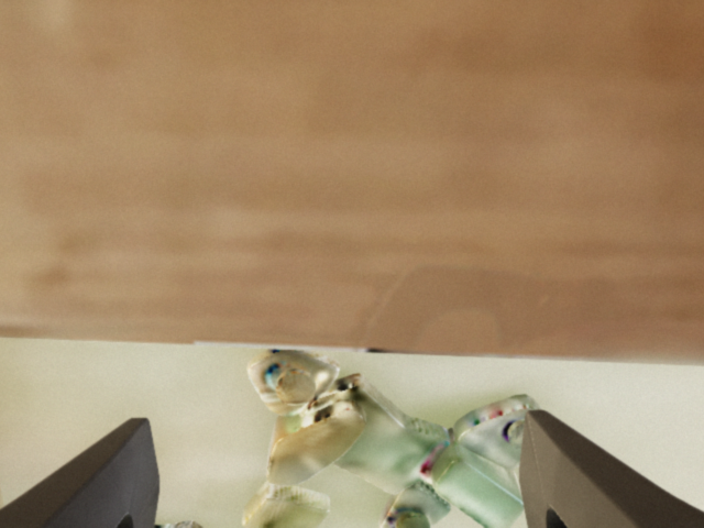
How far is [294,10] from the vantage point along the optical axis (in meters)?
0.092

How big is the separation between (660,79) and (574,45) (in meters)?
0.012

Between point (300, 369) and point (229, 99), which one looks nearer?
point (229, 99)

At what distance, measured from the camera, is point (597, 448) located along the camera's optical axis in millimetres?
96

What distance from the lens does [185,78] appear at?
0.095 meters

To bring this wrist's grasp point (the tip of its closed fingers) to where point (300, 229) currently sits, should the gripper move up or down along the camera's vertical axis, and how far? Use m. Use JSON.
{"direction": "up", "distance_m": 0.033}

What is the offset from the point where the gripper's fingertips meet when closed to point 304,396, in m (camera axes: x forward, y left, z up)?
(0.001, 0.005, 0.007)

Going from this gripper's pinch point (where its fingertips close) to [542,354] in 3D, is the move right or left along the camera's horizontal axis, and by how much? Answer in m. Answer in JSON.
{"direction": "right", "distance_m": 0.032}

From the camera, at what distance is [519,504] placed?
0.414ft

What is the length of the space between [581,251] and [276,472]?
2.38 inches

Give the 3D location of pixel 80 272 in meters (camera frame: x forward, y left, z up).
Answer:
(0.107, 0.040, -0.001)

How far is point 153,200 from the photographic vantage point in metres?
0.103

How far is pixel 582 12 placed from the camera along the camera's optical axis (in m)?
0.093

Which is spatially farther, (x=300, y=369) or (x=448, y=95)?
(x=300, y=369)

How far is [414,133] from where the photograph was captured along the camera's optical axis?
9.9 centimetres

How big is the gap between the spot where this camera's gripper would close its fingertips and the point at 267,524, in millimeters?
28

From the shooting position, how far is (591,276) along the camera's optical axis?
11.0cm

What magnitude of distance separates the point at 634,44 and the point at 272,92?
0.152ft

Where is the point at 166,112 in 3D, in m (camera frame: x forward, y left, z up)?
(0.097, 0.024, 0.020)

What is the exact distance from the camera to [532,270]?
0.109 meters

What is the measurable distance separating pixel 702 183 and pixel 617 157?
13mm

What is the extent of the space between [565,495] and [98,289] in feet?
0.232

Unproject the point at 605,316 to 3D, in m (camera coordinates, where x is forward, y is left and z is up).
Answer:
(0.113, -0.038, -0.008)

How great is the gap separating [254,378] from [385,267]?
30 millimetres
